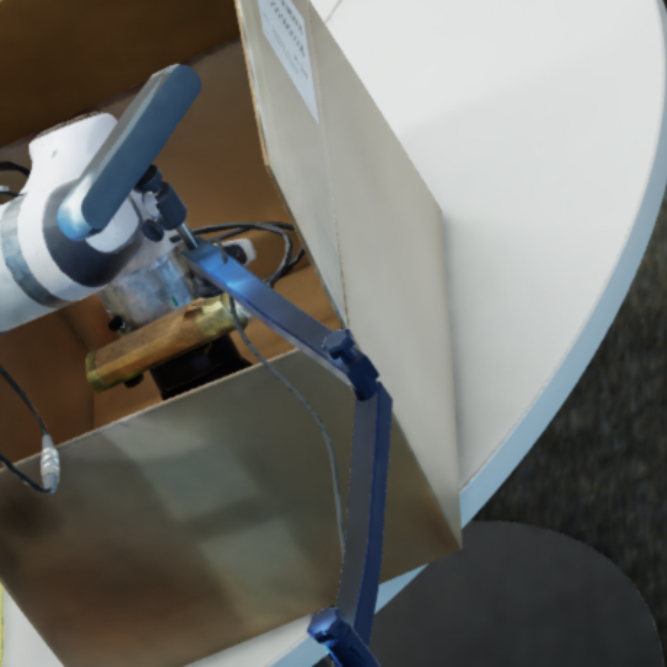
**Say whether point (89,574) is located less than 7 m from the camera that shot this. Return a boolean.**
True

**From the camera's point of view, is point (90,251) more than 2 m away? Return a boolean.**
True

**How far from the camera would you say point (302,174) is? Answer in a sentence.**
I'd say 3.42 m.

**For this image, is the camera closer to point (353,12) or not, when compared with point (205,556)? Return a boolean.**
False

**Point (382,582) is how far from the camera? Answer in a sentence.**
That's 3.54 m.

